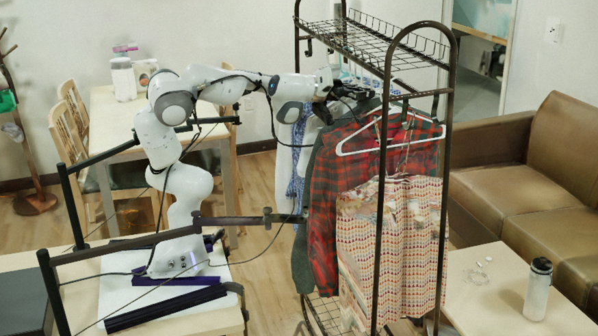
the point at 297,88 camera distance (m)	1.77
the white water bottle @ 542,267 distance from lens (m)	2.10
the clothes rack @ 408,29 distance from viewpoint (m)	1.55
the point at 278,273 distance from viewpoint (m)	3.30
camera range to the point at 343,66 (m)	2.29
proximity winner the point at 460,126 vs the point at 100,266	point at 100,266
distance from camera to the point at 366,315 (m)	2.09
the point at 589,287 distance from lens (m)	2.43
